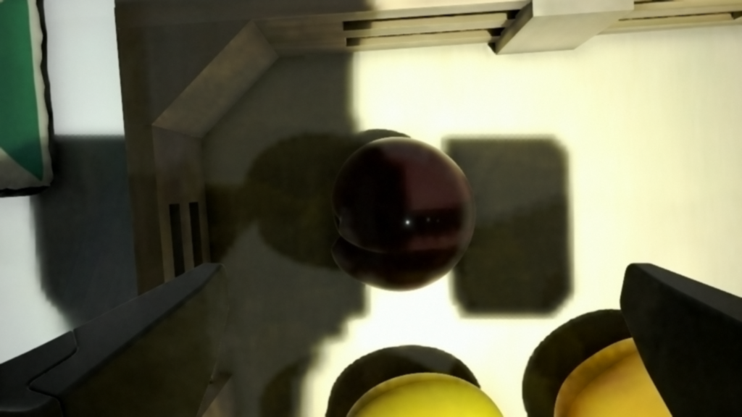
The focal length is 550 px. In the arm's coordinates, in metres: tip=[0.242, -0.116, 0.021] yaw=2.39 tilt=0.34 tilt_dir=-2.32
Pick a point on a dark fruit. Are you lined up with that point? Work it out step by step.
Dark fruit: pixel (409, 216)
Where the gripper would land: (407, 254)
Offset right in the image ≈ 0.000 m
Offset up in the image ≈ 0.012 m
Image right, in the arm's axes = (cos(yaw), sin(yaw)) = (cos(2.39), sin(2.39)) = (-0.731, 0.683)
Image up, in the arm's axes = (-sin(yaw), cos(yaw)) = (-0.683, -0.731)
Move = offset right × image right + offset up × image up = 0.000 × (-0.731, 0.683) + 0.012 × (-0.683, -0.731) = (-0.008, -0.009) m
New position = tip + move = (0.242, -0.116) + (-0.008, -0.009) = (0.234, -0.125) m
Length of the move = √((-0.008)² + (-0.009)²) = 0.012 m
Lined up (within 0.02 m)? 0.012 < 0.02, so yes
